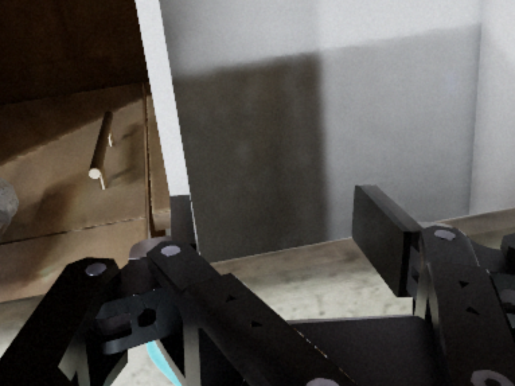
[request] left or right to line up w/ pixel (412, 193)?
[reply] right
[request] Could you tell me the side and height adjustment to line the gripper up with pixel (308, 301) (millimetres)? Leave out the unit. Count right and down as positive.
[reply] 37, 81
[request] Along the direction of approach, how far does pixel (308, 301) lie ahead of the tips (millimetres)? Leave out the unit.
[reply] 57
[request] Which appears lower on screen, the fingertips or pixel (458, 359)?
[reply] pixel (458, 359)
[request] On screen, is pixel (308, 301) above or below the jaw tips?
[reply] below
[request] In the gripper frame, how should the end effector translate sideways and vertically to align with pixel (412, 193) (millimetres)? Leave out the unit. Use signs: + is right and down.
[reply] 164, 79
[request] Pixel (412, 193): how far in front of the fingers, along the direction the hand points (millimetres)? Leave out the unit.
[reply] 196
